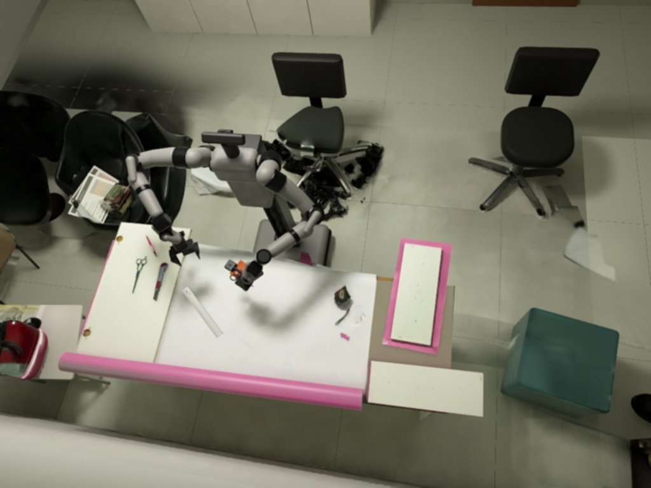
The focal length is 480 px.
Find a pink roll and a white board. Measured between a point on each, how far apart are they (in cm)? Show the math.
Pink roll: at (110, 370), depth ≈ 211.8 cm
White board: at (391, 379), depth ≈ 200.8 cm
Offset in the image plane ≈ 122.5 cm
Depth offset = 211.8 - 200.8 = 11.0 cm
Distance = sqrt(offset in the image plane^2 + depth offset^2) = sqrt(122.5^2 + 11.0^2) = 123.0 cm
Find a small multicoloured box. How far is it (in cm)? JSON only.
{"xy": [128, 195], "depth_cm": 310.3}
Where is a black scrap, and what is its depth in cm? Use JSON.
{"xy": [372, 161], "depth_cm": 347.2}
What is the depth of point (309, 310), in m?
2.208
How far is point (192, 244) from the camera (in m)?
2.105
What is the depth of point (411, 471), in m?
2.664
